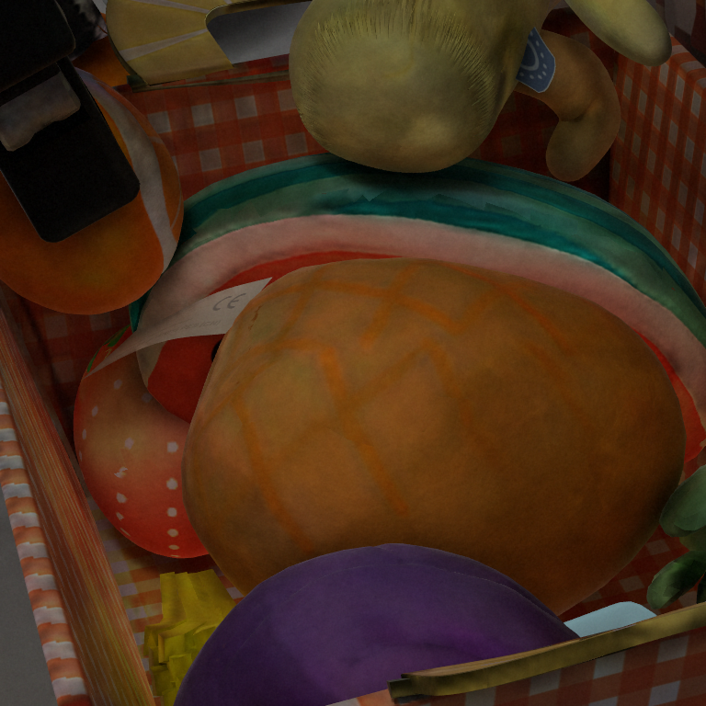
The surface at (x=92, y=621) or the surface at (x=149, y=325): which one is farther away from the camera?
The surface at (x=149, y=325)
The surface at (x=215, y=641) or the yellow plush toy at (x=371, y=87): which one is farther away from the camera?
The yellow plush toy at (x=371, y=87)
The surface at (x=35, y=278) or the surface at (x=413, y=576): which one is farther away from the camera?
The surface at (x=35, y=278)
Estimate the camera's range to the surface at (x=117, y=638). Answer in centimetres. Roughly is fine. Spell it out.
Fifty-five centimetres
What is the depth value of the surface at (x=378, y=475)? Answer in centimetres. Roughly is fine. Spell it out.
Fifty-one centimetres
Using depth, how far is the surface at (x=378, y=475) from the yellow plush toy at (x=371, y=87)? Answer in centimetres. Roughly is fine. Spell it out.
Nine centimetres
